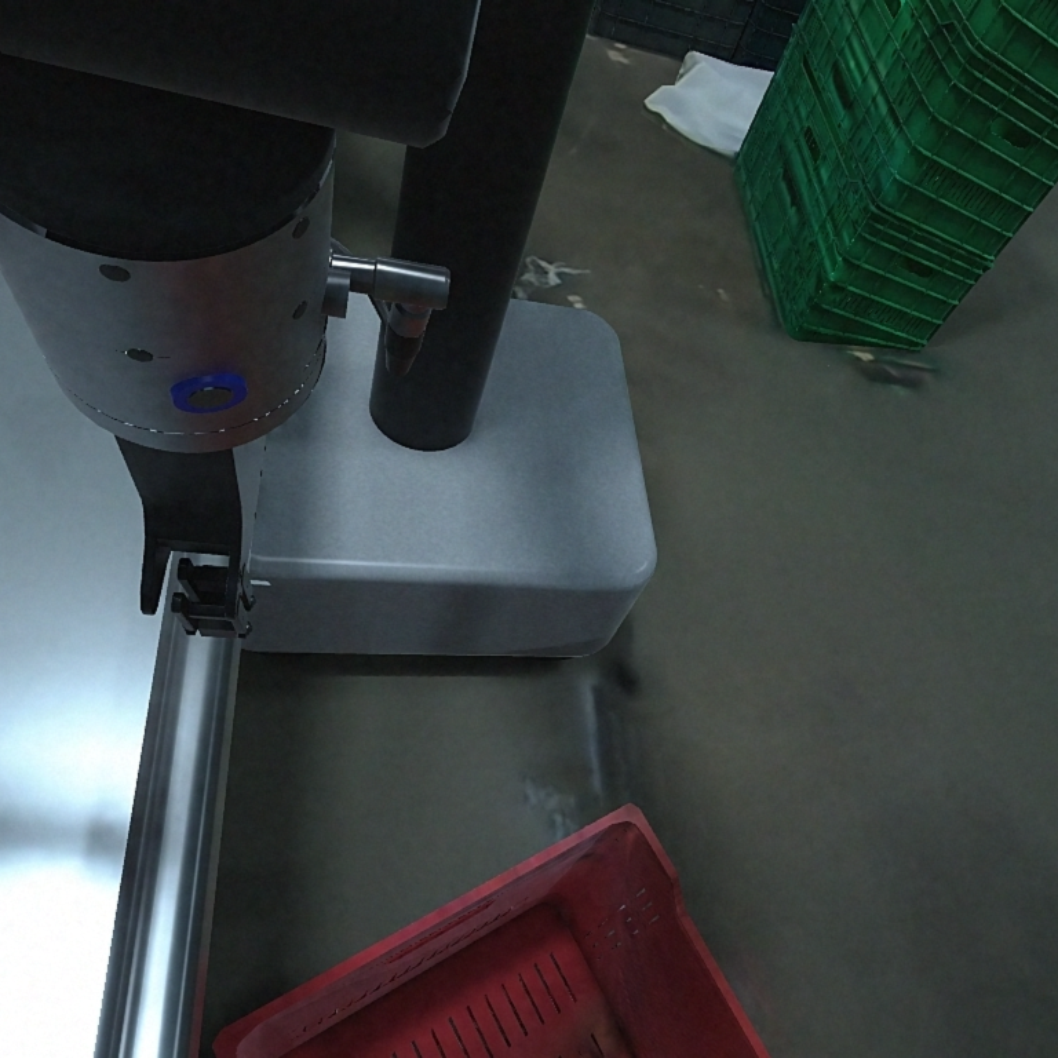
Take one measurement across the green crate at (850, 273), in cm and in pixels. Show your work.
Real size ≈ 63.2 cm
Edges: (749, 127), (927, 343)
Size in the image = sqrt((927 - 749)^2 + (343 - 127)^2) = 280 px
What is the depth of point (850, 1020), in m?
1.16
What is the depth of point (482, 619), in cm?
112.3
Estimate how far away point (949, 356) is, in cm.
206.1
